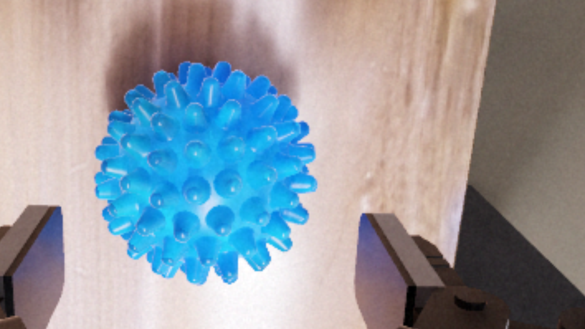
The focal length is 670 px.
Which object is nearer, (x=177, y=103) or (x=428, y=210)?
(x=177, y=103)

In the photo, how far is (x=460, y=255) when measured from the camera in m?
0.942

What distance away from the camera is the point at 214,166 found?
0.580 ft

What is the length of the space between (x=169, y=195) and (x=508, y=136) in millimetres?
1093

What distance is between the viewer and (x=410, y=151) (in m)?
0.243

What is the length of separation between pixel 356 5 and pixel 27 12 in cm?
10.9

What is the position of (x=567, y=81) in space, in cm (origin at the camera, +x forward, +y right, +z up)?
(117.3, 44.9, 13.8)

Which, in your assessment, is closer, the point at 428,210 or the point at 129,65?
the point at 129,65

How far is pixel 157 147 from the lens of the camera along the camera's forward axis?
0.587ft

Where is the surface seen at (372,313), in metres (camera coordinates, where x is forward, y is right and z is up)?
(0.143, 0.016, -0.031)

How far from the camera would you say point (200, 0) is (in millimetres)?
218

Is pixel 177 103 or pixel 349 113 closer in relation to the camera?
pixel 177 103

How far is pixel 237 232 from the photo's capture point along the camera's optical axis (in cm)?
18.4

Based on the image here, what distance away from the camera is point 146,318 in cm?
25.4

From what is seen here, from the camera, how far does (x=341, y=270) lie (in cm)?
25.6

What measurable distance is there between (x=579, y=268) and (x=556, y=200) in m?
0.145

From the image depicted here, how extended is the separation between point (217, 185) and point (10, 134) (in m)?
0.094
